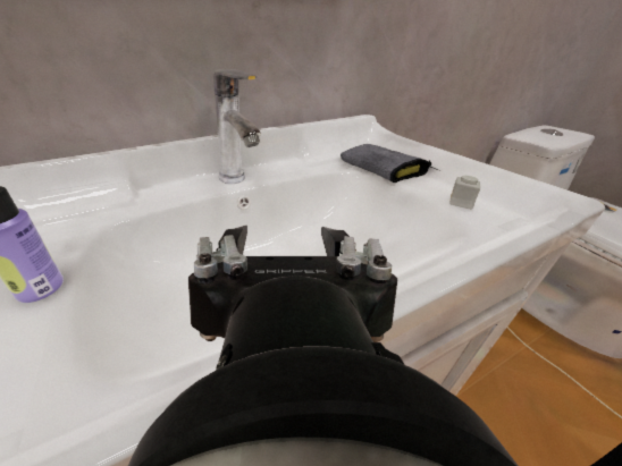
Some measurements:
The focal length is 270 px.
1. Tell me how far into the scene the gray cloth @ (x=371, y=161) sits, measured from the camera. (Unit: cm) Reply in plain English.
In this image, the depth of the gray cloth @ (x=371, y=161) is roughly 57.3 cm.
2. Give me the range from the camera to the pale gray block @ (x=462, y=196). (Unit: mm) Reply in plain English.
Seen from the camera, the pale gray block @ (x=462, y=196) lies at a depth of 472 mm.
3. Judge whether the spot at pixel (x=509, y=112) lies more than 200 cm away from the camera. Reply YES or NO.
NO
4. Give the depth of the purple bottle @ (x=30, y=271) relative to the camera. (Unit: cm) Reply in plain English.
Looking through the camera, the purple bottle @ (x=30, y=271) is about 23.4 cm away.
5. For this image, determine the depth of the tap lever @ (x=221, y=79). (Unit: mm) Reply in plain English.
From the viewpoint of this photo, the tap lever @ (x=221, y=79) is 402 mm away.
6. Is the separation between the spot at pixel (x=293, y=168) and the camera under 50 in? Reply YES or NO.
YES
